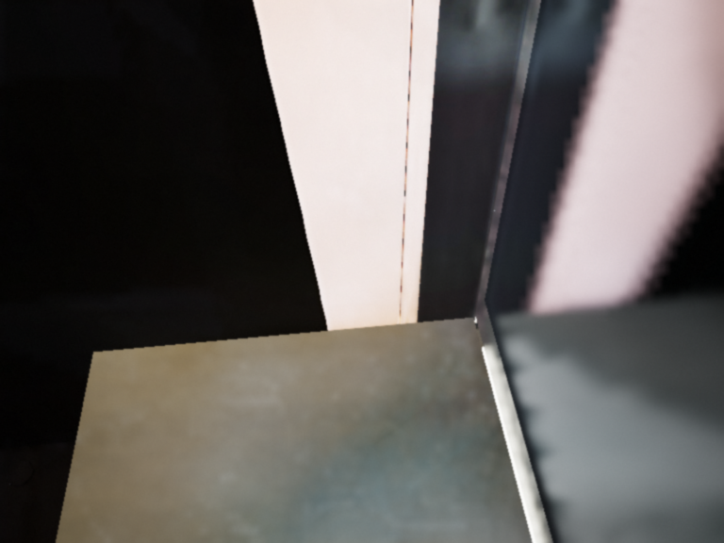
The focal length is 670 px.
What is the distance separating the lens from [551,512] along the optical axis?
1.743 ft

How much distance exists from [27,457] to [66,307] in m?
0.298

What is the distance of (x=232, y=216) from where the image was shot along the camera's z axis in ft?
1.940

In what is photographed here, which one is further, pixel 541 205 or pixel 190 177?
pixel 190 177

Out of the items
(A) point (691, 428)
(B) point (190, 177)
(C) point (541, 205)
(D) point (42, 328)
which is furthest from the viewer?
(D) point (42, 328)

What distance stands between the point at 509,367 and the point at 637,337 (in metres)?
0.271

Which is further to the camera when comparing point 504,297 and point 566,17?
point 504,297

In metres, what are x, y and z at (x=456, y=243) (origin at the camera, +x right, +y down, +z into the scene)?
(0.092, -0.027, 0.647)

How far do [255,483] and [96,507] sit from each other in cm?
14.1

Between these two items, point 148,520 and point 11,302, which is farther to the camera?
point 11,302

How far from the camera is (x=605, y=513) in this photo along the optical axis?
16.49 inches

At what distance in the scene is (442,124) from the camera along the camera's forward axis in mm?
540

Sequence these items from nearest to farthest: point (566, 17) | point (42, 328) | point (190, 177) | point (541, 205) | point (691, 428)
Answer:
point (691, 428) → point (566, 17) → point (541, 205) → point (190, 177) → point (42, 328)

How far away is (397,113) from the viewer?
52.6 centimetres

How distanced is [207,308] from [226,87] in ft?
0.863

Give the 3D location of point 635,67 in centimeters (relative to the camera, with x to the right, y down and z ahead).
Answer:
(13.5, -10.0, 33.0)

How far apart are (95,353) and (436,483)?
1.237ft

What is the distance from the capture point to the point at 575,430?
0.460 m

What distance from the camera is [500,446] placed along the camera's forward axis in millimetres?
630

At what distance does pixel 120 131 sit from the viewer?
1.686 ft

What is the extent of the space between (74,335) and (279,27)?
0.408m

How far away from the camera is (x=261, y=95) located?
50.3 centimetres

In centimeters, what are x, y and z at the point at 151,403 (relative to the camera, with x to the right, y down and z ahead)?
(-21.0, 13.1, 66.7)
